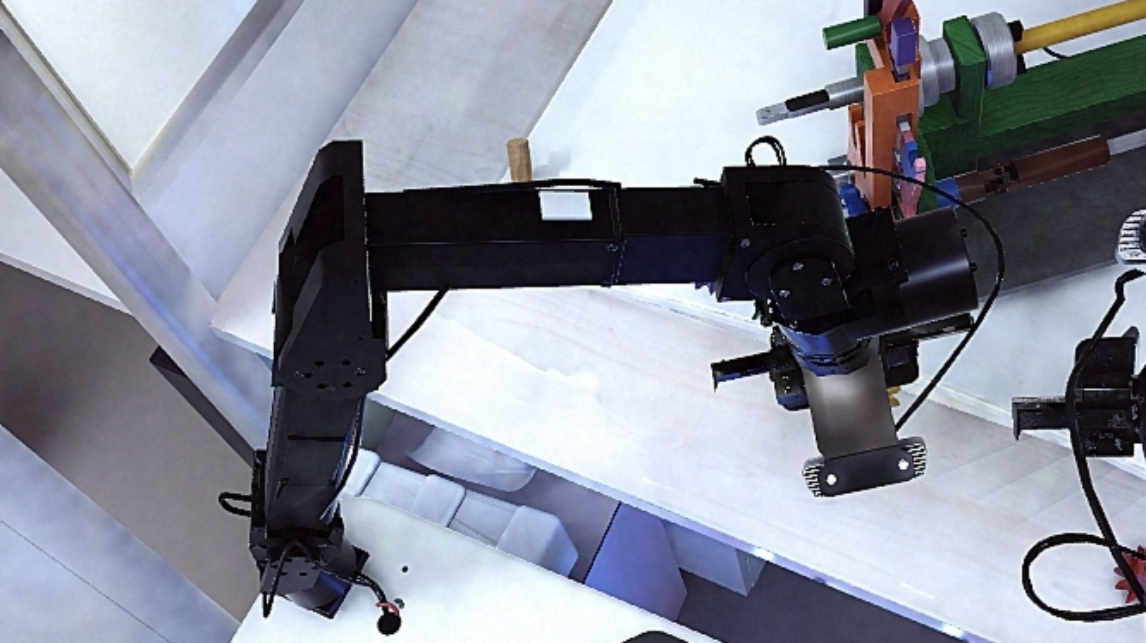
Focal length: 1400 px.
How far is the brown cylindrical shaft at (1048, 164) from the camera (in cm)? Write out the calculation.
Physical span: about 10.9 cm
Edges: (958, 191), (1109, 147)
Span in the image = sqrt((1109 - 958)^2 + (191 - 147)^2) = 157 px
Distance = focal length * physical span / span in the image = 1400 * 10.9 / 157 = 97.2 cm
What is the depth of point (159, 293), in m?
1.155
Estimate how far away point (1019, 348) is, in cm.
103.8
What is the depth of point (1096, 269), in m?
1.054
